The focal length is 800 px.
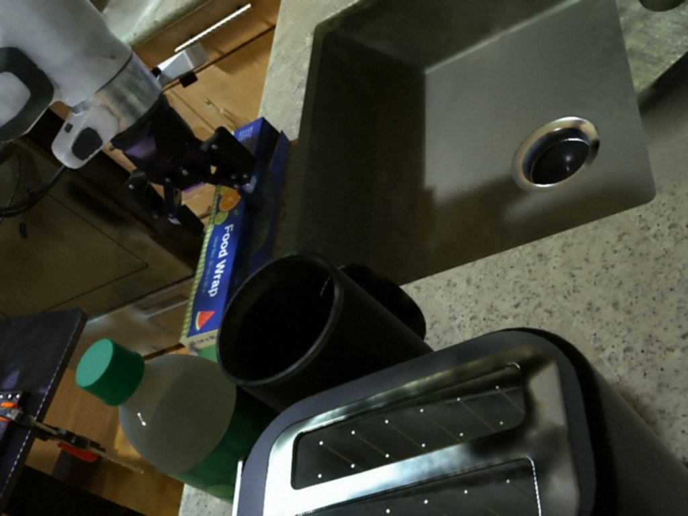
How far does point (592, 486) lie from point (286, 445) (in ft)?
0.606

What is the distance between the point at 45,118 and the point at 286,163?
3.433 ft

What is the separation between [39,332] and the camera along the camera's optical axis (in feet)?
4.514

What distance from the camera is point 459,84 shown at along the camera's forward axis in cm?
114.0

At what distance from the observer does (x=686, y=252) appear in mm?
601

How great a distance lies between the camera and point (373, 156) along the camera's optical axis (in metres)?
1.169

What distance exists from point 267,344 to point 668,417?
0.293 meters

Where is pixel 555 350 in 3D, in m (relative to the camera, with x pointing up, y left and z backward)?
(-0.045, -0.104, -0.394)

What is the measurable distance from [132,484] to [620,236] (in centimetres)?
189.0

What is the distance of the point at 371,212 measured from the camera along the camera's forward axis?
1.102 metres

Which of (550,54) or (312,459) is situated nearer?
(312,459)

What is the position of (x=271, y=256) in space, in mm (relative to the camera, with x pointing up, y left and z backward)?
(1, 83, -913)

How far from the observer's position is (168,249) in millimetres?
2038

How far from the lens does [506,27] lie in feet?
3.719

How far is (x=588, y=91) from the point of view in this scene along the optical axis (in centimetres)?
98.0

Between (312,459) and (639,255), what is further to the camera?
(639,255)

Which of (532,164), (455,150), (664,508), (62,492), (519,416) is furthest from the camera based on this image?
(62,492)

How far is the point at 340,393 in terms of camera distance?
465 millimetres

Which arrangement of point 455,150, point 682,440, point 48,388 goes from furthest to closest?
point 48,388
point 455,150
point 682,440

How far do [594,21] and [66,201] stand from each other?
4.345ft

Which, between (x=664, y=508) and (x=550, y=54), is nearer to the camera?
(x=664, y=508)

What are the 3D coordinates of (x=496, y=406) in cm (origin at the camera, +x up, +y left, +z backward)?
(-8.1, -8.3, -43.8)

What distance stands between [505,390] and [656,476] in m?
0.086
